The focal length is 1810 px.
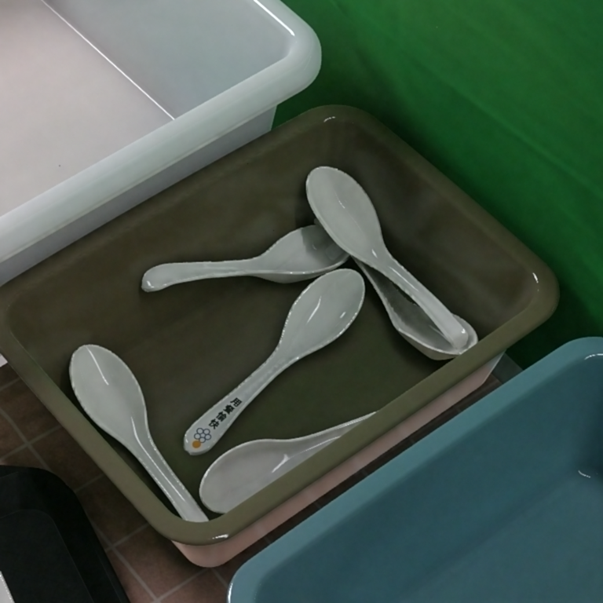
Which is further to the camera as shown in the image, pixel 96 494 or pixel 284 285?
pixel 284 285

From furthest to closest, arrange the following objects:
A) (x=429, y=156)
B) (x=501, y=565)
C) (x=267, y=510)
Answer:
(x=429, y=156)
(x=501, y=565)
(x=267, y=510)

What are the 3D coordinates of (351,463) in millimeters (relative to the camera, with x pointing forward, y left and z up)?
(1103, -30, -99)

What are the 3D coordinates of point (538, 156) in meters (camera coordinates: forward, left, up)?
(1.093, -0.143, 0.087)

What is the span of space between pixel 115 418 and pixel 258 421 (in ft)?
0.297

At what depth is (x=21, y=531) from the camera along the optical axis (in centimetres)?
109.7

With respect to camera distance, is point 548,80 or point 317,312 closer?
point 548,80

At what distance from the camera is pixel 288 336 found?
3.894 ft

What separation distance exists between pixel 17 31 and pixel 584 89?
0.526 m

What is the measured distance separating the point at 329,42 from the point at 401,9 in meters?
0.106

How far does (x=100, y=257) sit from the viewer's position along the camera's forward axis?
3.719 ft

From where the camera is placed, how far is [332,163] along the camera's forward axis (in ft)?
4.016

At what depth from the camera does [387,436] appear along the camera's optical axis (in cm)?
111.0

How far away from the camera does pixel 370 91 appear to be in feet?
4.011

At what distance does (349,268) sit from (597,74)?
256mm

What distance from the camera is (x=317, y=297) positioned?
1201 millimetres

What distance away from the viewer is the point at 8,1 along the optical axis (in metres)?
1.400
